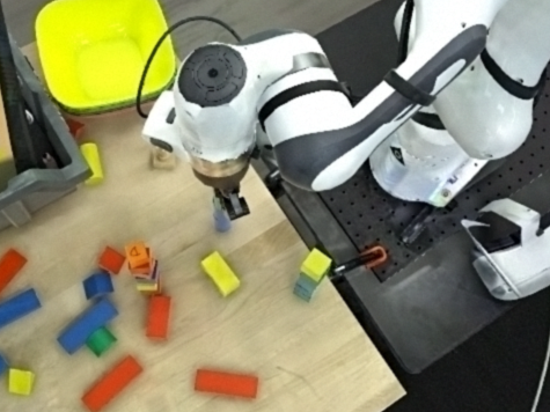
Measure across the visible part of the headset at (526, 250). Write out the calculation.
Actual size ≈ 16.8 cm
Opposite edges: (494, 200), (548, 285)
Size in the image = √((548 − 494)² + (285 − 200)²) = 101 px
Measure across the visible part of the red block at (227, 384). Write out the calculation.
Actual size ≈ 8.9 cm
Opposite edges: (195, 380), (257, 388)
Size in the image = √((257 − 195)² + (388 − 380)²) = 63 px
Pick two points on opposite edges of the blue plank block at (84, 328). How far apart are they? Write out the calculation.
Actual size ≈ 8.9 cm
Opposite edges: (63, 347), (112, 305)
Size in the image = √((112 − 63)² + (347 − 305)²) = 65 px
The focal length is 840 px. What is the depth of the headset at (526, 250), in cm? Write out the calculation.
Depth = focal length × actual size ÷ size in the image = 840 × 16.8 ÷ 101 = 139.7 cm
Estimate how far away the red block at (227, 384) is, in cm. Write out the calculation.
Depth = focal length × actual size ÷ size in the image = 840 × 8.9 ÷ 63 = 118.7 cm
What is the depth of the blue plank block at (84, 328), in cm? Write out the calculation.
Depth = focal length × actual size ÷ size in the image = 840 × 8.9 ÷ 65 = 115.0 cm
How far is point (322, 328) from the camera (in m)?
1.277
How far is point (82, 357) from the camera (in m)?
1.233
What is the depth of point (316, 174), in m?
0.866
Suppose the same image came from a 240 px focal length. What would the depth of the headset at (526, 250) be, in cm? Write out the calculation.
Depth = focal length × actual size ÷ size in the image = 240 × 16.8 ÷ 101 = 39.9 cm
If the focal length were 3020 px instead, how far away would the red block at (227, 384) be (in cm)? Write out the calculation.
Depth = focal length × actual size ÷ size in the image = 3020 × 8.9 ÷ 63 = 426.6 cm
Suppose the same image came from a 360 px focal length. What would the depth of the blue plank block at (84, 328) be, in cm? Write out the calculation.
Depth = focal length × actual size ÷ size in the image = 360 × 8.9 ÷ 65 = 49.3 cm
